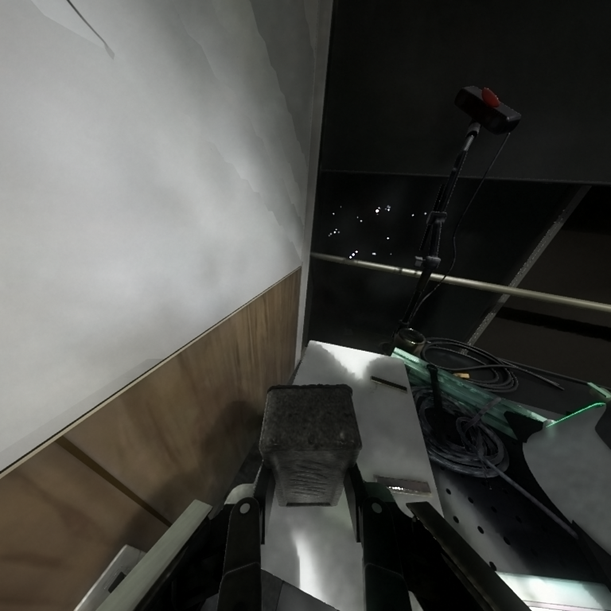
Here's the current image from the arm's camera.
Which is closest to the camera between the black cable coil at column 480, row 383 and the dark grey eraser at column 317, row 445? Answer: the dark grey eraser
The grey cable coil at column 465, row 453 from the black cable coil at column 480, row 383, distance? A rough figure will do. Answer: ~0.20 metres
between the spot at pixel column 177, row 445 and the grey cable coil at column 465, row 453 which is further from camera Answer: the spot at pixel column 177, row 445
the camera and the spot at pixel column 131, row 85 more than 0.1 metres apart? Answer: yes
